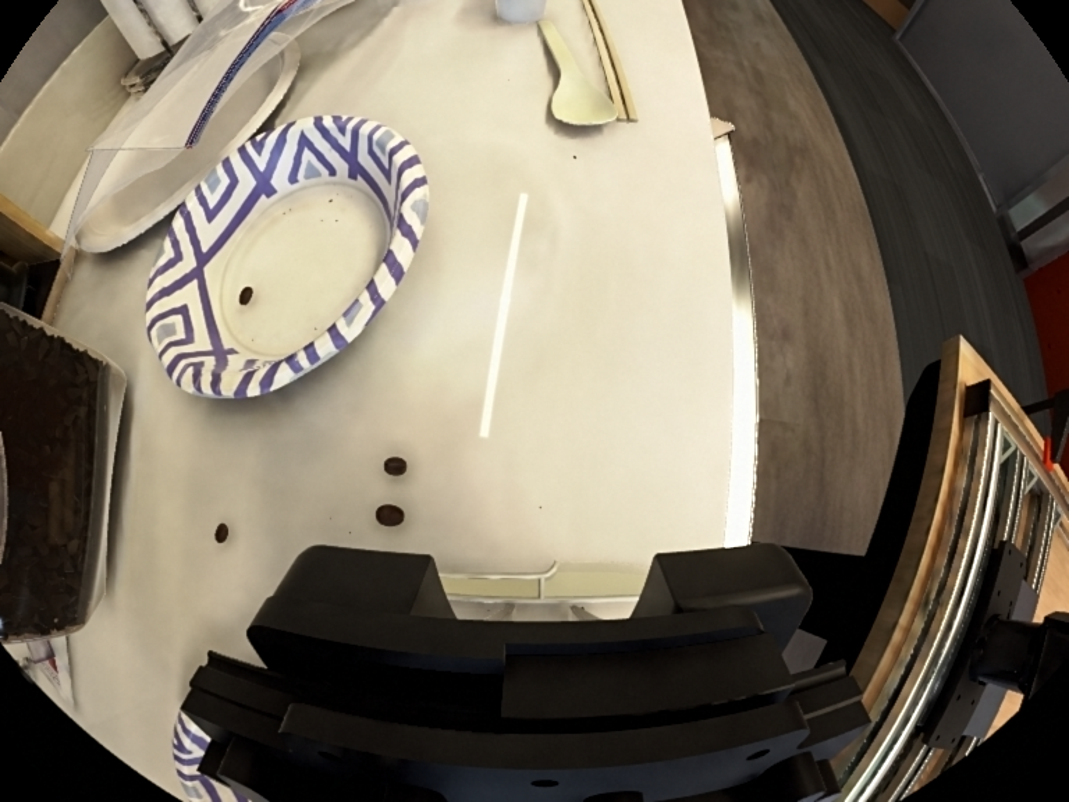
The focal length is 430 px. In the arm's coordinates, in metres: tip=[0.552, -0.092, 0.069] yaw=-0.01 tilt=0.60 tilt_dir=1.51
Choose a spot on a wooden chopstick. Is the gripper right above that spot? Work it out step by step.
Wooden chopstick: pixel (620, 107)
Where the gripper would land: (541, 609)
Error right in the picture: about 0.047 m
Error up in the picture: about 0.262 m
Picture right, in the arm's axes = (cos(yaw), sin(yaw)) = (cos(-0.01), sin(-0.01)) = (1.000, -0.010)
Picture up, in the arm's axes = (-sin(yaw), cos(yaw)) = (0.010, 1.000)
Move = error right * picture right + error up * picture up = 0.047 * (1.000, -0.010) + 0.262 * (0.010, 1.000) = (0.050, 0.262) m
Goal = tip + move = (0.552, -0.092) + (0.050, 0.262) = (0.602, 0.170) m
Length of the move = sqrt(0.050^2 + 0.262^2) = 0.267 m
Lined up (within 0.02 m)? 0.267 >= 0.02, so no
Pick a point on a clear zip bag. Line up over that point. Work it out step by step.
Clear zip bag: pixel (201, 68)
Where the gripper would land: (541, 609)
Error right in the picture: about -0.189 m
Error up in the picture: about 0.254 m
Picture right, in the arm's axes = (cos(yaw), sin(yaw)) = (cos(-0.01), sin(-0.01)) = (1.000, -0.010)
Picture up, in the arm's axes = (-sin(yaw), cos(yaw)) = (0.010, 1.000)
Move = error right * picture right + error up * picture up = -0.189 * (1.000, -0.010) + 0.254 * (0.010, 1.000) = (-0.186, 0.256) m
Goal = tip + move = (0.552, -0.092) + (-0.186, 0.256) = (0.366, 0.164) m
Length of the move = sqrt((-0.186)^2 + 0.256^2) = 0.316 m
Lined up before the move (within 0.02 m)? 0.316 >= 0.02, so no
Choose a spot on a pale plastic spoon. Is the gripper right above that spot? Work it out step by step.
Pale plastic spoon: pixel (589, 100)
Where the gripper would land: (541, 609)
Error right in the picture: about 0.029 m
Error up in the picture: about 0.265 m
Picture right, in the arm's axes = (cos(yaw), sin(yaw)) = (cos(-0.01), sin(-0.01)) = (1.000, -0.010)
Picture up, in the arm's axes = (-sin(yaw), cos(yaw)) = (0.010, 1.000)
Move = error right * picture right + error up * picture up = 0.029 * (1.000, -0.010) + 0.265 * (0.010, 1.000) = (0.032, 0.265) m
Goal = tip + move = (0.552, -0.092) + (0.032, 0.265) = (0.584, 0.173) m
Length of the move = sqrt(0.032^2 + 0.265^2) = 0.267 m
Lined up (within 0.02 m)? 0.267 >= 0.02, so no
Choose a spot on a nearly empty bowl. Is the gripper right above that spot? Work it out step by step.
Nearly empty bowl: pixel (273, 231)
Where the gripper would land: (541, 609)
Error right in the picture: about -0.144 m
Error up in the picture: about 0.177 m
Picture right, in the arm's axes = (cos(yaw), sin(yaw)) = (cos(-0.01), sin(-0.01)) = (1.000, -0.010)
Picture up, in the arm's axes = (-sin(yaw), cos(yaw)) = (0.010, 1.000)
Move = error right * picture right + error up * picture up = -0.144 * (1.000, -0.010) + 0.177 * (0.010, 1.000) = (-0.142, 0.178) m
Goal = tip + move = (0.552, -0.092) + (-0.142, 0.178) = (0.410, 0.086) m
Length of the move = sqrt((-0.142)^2 + 0.178^2) = 0.228 m
Lined up (within 0.02 m)? 0.228 >= 0.02, so no
